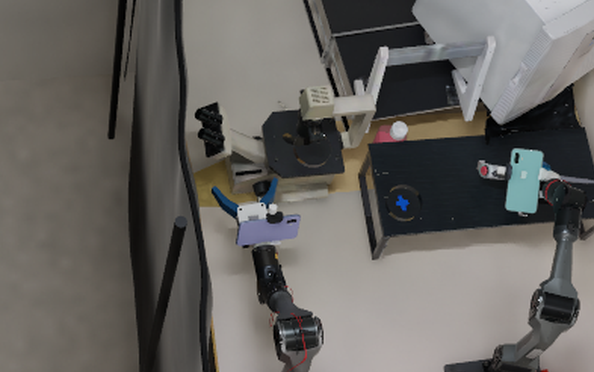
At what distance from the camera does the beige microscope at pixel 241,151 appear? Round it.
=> The beige microscope at pixel 241,151 sits about 3.3 m away.
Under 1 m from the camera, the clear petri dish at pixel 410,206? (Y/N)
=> N
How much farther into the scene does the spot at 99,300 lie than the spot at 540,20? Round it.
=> The spot at 99,300 sits 1.0 m further back.
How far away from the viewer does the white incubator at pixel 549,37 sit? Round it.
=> 3.1 m, roughly.
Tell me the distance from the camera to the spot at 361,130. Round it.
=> Around 3.3 m.
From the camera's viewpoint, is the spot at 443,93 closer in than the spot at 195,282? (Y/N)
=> N
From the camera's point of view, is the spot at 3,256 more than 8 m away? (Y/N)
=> N
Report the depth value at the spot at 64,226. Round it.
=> Maybe 4.2 m.
